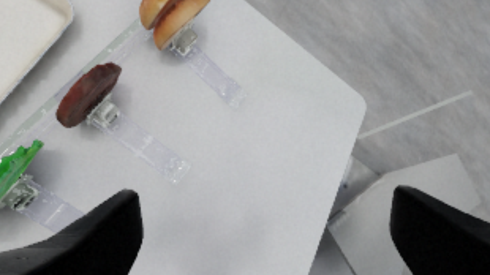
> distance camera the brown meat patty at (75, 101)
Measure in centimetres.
29.8
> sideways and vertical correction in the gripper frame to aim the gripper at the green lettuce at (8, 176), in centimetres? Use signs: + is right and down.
-21.6, 5.1
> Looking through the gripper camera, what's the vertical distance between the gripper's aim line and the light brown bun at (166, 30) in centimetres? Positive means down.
-6.1
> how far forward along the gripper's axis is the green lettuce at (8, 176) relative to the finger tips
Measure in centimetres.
13.5
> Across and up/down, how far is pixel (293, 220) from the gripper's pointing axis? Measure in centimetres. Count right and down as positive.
6.1, 22.9
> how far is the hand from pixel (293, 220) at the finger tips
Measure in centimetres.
39.0
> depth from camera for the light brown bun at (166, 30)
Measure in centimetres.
35.8
